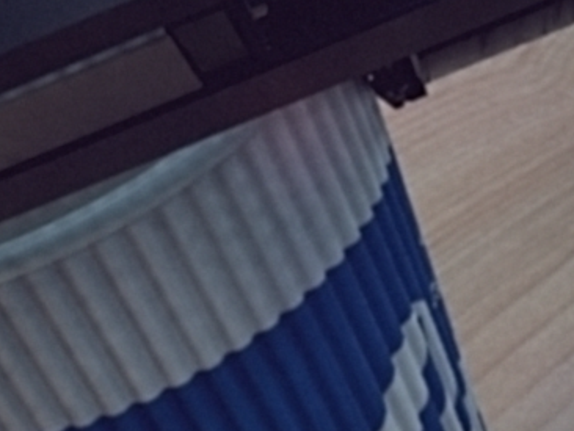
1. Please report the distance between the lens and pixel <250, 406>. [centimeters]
20.2 cm
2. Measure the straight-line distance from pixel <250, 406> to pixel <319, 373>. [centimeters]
0.9 cm
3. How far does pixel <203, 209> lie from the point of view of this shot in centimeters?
19.0 cm
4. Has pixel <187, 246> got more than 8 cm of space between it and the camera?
yes
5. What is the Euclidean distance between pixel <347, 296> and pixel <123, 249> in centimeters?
2.9 cm
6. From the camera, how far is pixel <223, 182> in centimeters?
19.0 cm
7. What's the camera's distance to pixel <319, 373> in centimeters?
20.6 cm
